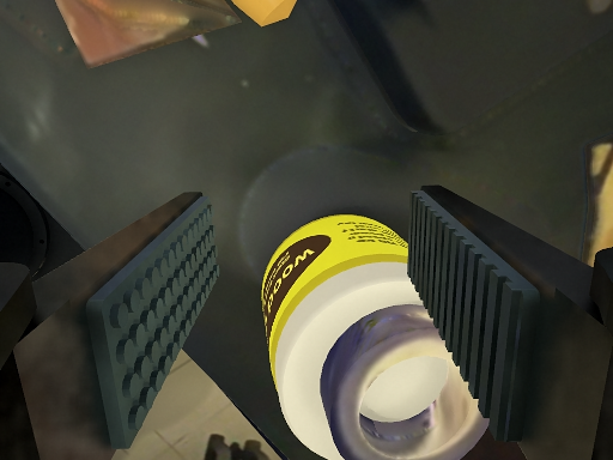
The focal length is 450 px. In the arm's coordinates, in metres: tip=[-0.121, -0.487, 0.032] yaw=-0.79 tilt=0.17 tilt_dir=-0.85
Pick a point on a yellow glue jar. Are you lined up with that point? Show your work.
Yellow glue jar: at (314, 265)
Where the gripper would land: (277, 172)
Gap right in the image ≈ 0.008 m
Gap up in the image ≈ -0.026 m
Image right, in the arm's axes = (cos(yaw), sin(yaw)) = (cos(-0.79), sin(-0.79)) = (0.704, -0.710)
Image up, in the arm's axes = (-sin(yaw), cos(yaw)) = (0.710, 0.704)
Move = gap right × image right + gap up × image up = 0.008 × (0.704, -0.710) + (-0.026) × (0.710, 0.704) = (-0.013, -0.024) m
New position = tip + move = (-0.121, -0.487) + (-0.013, -0.024) = (-0.134, -0.511) m
Length of the move = √((-0.013)² + (-0.024)²) = 0.027 m
Lined up (within 0.02 m)? 0.027 ≥ 0.02, so no
